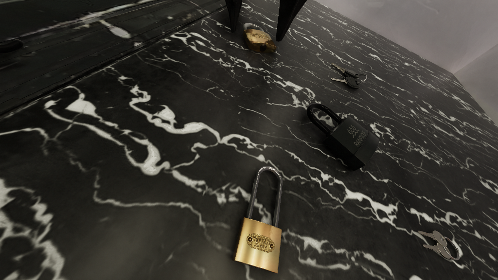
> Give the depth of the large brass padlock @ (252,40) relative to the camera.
Somewhere near 0.263 meters.
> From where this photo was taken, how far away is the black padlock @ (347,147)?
I'd say 0.180 meters.
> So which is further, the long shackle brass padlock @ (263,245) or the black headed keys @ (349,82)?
The black headed keys lies farther out.
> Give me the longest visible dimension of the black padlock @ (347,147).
It measures roughly 0.086 meters.
